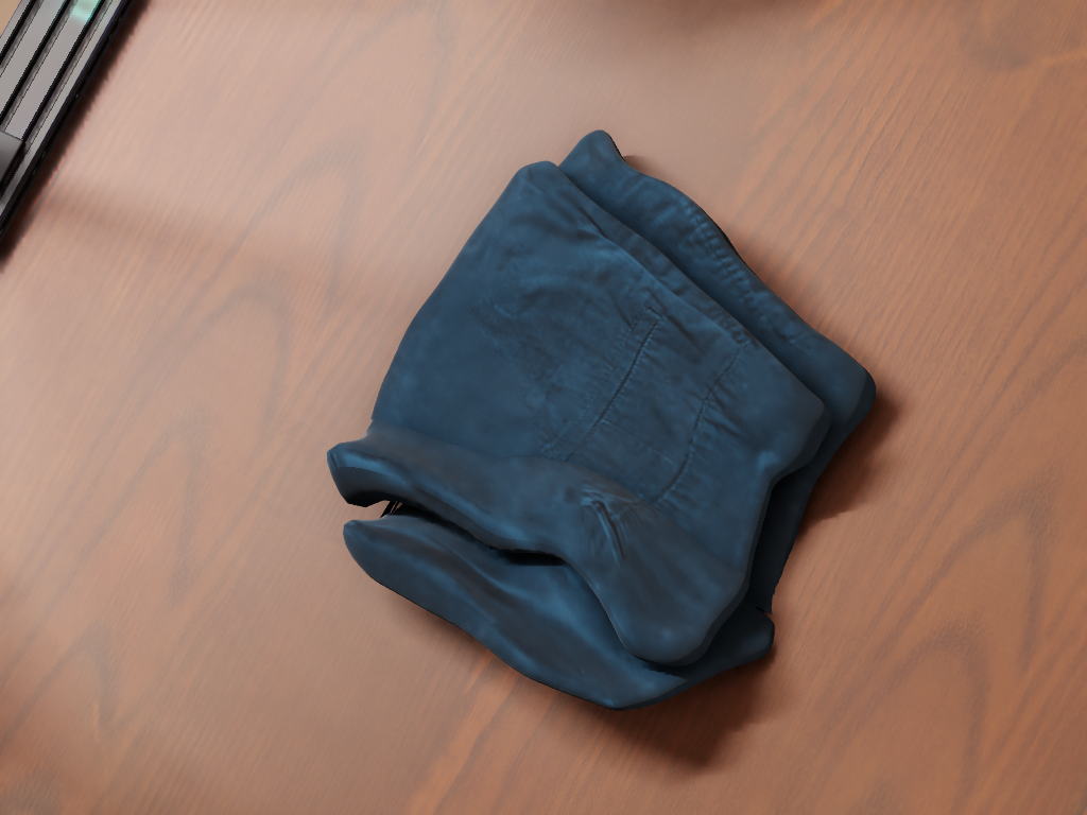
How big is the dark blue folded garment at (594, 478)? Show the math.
Actual size ≈ 26.9 cm
Opposite edges: (486, 647), (739, 254)
Size in pixels = sqrt((739 - 486)^2 + (647 - 254)^2) = 467 px
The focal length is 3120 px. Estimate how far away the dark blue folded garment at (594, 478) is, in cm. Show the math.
Distance = focal length * actual size / size in pixels = 3120 * 26.9 / 467 = 179.7 cm
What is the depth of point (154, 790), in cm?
182.4
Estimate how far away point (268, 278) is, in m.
1.892
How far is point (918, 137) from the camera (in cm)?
186.0
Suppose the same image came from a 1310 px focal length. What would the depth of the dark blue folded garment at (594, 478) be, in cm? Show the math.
Distance = focal length * actual size / size in pixels = 1310 * 26.9 / 467 = 75.5 cm
